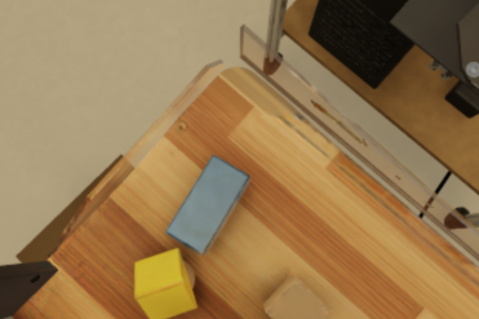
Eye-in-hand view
Q1. How long is the blue rectangular block seen at (214,193) at its longest point?
A1. close to 6.0 cm

Q2. Edge to edge, how wide is the blue rectangular block seen at (214,193)?
A2. Approximately 3.0 cm.

Q3. Straight-line distance, the yellow block seen at (152,283) to the blue rectangular block seen at (214,193)?
A3. I'd say 6.7 cm.

Q4. Please tell me the depth of the yellow block seen at (152,283) as seen from the camera.
A4. 21.0 cm.

Q5. How much is the width of the yellow block seen at (152,283)?
A5. I'd put it at 3.3 cm.

Q6. What's the distance to the wooden cube seen at (302,302) from the camera position?
A6. 22.6 cm, roughly.

